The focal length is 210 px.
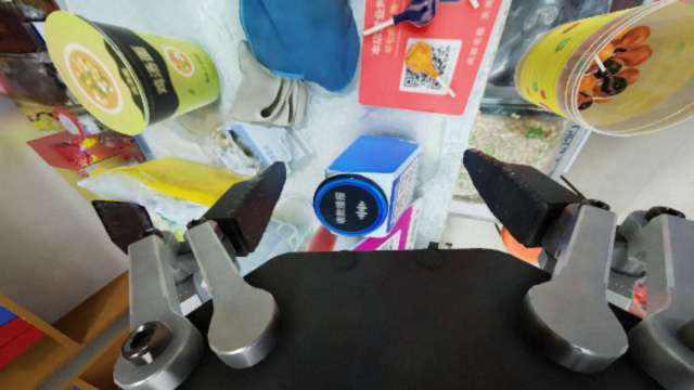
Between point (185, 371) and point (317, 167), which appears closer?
point (185, 371)

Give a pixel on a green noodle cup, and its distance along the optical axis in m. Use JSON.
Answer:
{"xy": [181, 72], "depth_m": 0.241}

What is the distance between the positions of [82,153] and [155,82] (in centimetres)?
93.3

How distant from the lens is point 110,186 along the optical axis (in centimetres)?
30.0

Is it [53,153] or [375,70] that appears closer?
[375,70]

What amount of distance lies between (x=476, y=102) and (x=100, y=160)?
49.35 inches

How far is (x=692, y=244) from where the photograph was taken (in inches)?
1.58

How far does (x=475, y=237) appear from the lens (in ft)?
4.44

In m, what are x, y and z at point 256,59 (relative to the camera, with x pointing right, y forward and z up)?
(-0.102, 0.240, 0.153)

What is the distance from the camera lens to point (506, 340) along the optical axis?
3.5cm

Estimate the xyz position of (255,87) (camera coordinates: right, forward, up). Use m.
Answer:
(-0.107, 0.249, 0.126)

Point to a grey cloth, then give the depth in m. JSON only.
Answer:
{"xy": [254, 99], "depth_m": 0.243}

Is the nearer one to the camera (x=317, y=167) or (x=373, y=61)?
(x=373, y=61)

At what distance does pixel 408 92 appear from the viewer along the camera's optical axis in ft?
0.78

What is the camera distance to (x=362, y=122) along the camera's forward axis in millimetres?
272

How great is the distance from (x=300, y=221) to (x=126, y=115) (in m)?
0.23

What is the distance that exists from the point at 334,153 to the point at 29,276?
1372mm

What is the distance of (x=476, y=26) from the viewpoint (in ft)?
0.64

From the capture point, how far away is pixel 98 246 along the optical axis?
1.00 metres
